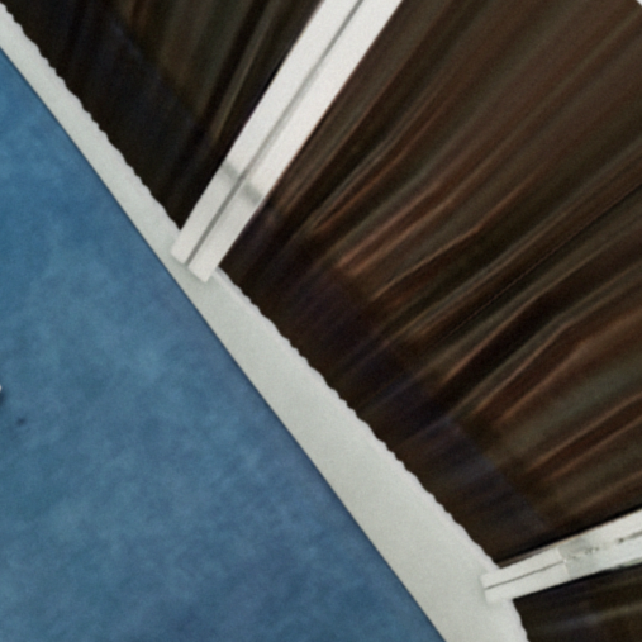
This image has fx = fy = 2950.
The depth of the point at (324,157) is 287 cm.
From the viewpoint of this photo, the point at (32,117) is 292 cm away.
The distance from the camera to the point at (131,465) is 288 cm.
The z-distance from the camera to the point at (77,474) is 287 cm.
The point at (185,433) lies at a distance from the point at (77,474) of about 11 cm.
A straight line from the point at (324,157) to the point at (131,465) would be 35 cm long.
The segment joining the point at (491,437) and the point at (32,117) has a length of 62 cm.
